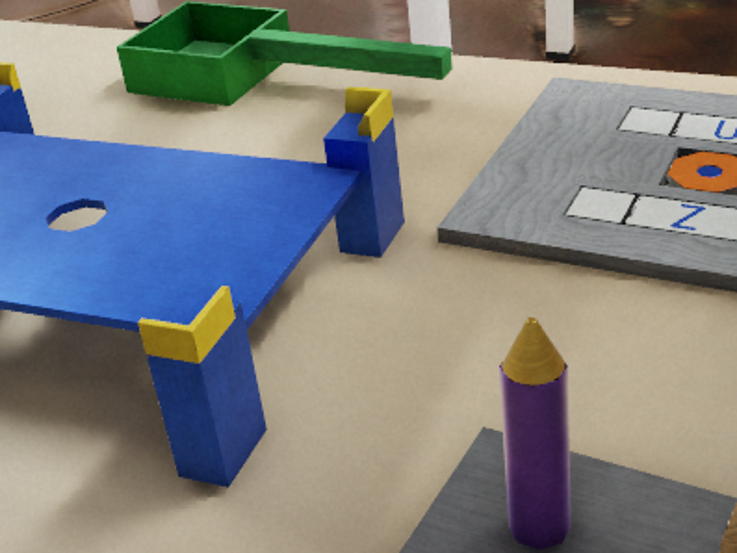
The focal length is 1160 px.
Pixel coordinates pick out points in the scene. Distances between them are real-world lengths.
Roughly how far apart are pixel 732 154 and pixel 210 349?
32.7 centimetres

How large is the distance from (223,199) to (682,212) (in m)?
0.225

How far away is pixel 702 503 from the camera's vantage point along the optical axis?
1.339 feet

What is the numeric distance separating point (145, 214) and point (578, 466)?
0.778 feet

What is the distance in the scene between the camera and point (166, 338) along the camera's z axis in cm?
42.2

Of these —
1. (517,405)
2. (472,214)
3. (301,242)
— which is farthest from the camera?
(472,214)

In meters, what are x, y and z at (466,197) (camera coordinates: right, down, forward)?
(0.052, -0.041, 0.606)

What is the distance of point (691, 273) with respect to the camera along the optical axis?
0.533 m

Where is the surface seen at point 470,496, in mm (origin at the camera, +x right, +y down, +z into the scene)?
(37, 80, 423)

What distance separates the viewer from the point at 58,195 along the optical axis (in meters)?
0.569

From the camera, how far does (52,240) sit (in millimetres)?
533

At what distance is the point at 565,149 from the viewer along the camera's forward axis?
2.093 feet

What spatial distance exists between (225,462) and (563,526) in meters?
0.135

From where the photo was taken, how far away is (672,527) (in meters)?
0.400

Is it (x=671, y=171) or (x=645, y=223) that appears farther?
(x=671, y=171)

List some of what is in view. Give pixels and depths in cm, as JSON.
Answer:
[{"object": "washer", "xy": [680, 179], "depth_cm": 59.8}, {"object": "pan", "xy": [218, 60], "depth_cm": 73.5}, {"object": "panel", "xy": [543, 149], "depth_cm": 64.1}]

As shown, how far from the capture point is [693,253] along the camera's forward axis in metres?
0.541

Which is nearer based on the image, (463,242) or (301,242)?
(301,242)
